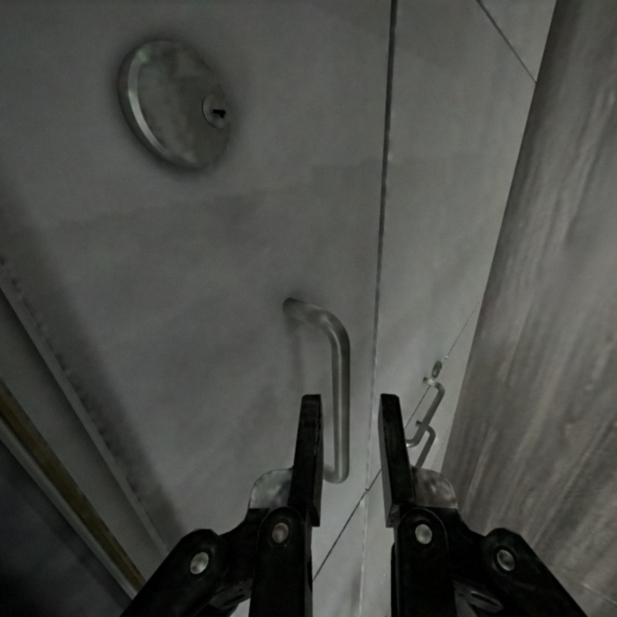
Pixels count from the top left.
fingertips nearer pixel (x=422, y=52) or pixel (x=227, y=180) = Pixel (x=227, y=180).
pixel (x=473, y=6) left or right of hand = Right.
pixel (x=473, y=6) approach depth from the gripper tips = 22.1 centimeters.
